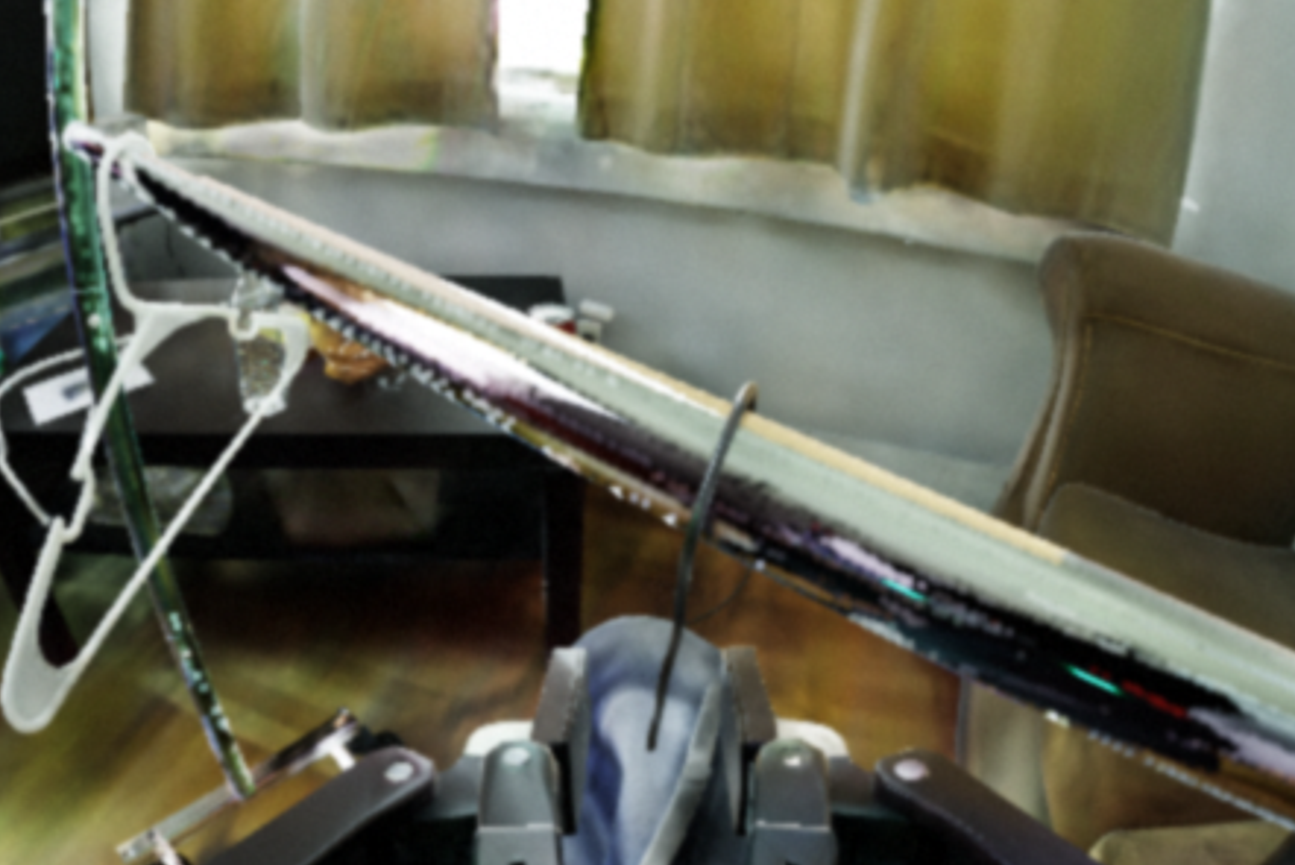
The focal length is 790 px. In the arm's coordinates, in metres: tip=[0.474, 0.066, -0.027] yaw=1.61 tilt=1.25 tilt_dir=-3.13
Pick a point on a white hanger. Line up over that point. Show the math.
White hanger: at (39, 684)
Where the gripper would land: (651, 721)
Offset right in the picture ≈ -0.288 m
Offset up in the picture ≈ 0.066 m
Picture right, in the arm's axes = (cos(yaw), sin(yaw)) = (cos(1.61), sin(1.61)) = (-0.039, 0.999)
Picture up, in the arm's axes = (-sin(yaw), cos(yaw)) = (-0.999, -0.039)
Move = offset right × picture right + offset up × picture up = -0.288 × (-0.039, 0.999) + 0.066 × (-0.999, -0.039) = (-0.055, -0.290) m
Target = tip + move = (0.474, 0.066) + (-0.055, -0.290) = (0.419, -0.224) m
Distance to move = √((-0.055)² + (-0.290)²) = 0.295 m
Already lined up (within 0.02 m)? 0.295 ≥ 0.02, so no
